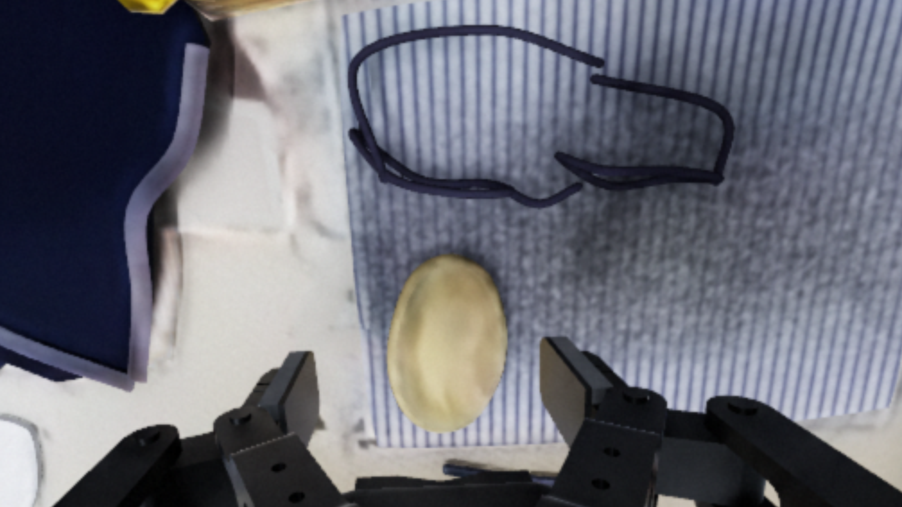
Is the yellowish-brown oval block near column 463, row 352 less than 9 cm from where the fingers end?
Yes.
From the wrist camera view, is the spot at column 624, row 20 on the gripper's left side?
No.
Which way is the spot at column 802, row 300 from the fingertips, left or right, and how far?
Right by 14.8 cm.
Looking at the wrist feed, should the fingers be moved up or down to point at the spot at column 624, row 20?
Up.
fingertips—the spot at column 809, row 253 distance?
15.6 cm.
